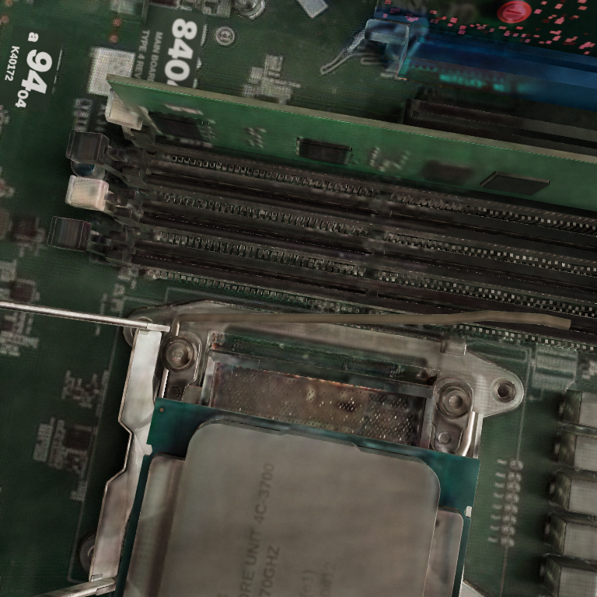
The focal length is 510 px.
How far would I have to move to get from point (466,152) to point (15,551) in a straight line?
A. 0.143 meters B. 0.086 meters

A

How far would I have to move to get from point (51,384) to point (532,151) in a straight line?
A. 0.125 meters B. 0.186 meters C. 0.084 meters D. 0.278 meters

A

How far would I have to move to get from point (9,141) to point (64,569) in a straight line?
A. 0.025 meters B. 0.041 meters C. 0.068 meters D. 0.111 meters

D

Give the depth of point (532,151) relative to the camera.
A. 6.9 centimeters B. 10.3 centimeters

B

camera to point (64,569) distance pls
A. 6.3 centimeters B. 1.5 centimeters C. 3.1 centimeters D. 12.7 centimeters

D

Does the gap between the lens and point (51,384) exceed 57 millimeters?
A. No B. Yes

B

